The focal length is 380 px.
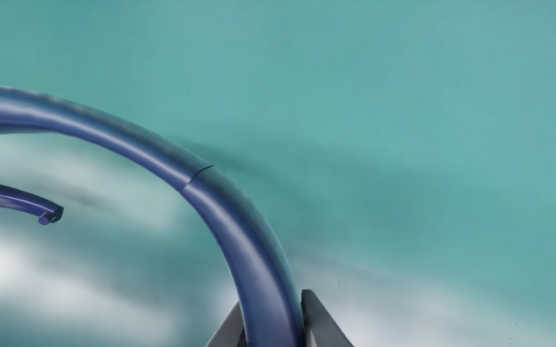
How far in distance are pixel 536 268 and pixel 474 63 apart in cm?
9.3

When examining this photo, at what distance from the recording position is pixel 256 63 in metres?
0.190

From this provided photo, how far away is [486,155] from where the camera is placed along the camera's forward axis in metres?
0.164

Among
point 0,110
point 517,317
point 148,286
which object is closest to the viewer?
point 0,110

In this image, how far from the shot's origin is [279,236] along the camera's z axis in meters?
0.168

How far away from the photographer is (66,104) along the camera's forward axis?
82 millimetres

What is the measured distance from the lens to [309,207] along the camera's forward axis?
169mm

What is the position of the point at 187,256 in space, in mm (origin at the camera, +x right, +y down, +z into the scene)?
(-41, 38, 172)

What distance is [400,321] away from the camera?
0.502 ft

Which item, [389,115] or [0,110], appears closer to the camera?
[0,110]

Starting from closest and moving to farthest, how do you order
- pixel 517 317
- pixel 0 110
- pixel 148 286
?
pixel 0 110
pixel 517 317
pixel 148 286

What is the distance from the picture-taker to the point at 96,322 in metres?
0.171

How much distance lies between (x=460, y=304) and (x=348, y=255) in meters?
0.048

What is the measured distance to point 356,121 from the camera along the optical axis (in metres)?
0.176

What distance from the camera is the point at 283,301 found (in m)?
0.080

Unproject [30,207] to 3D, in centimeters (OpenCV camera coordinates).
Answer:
(-9.3, 1.3, 14.0)

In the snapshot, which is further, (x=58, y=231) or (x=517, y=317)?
(x=58, y=231)

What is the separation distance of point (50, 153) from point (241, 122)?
102mm

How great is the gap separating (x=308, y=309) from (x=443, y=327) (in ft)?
0.282

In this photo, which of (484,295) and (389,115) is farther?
(389,115)

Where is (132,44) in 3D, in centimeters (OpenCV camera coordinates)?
(-7.9, -7.0, 20.4)

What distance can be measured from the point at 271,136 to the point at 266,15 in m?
0.067

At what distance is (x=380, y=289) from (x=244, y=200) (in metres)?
0.094
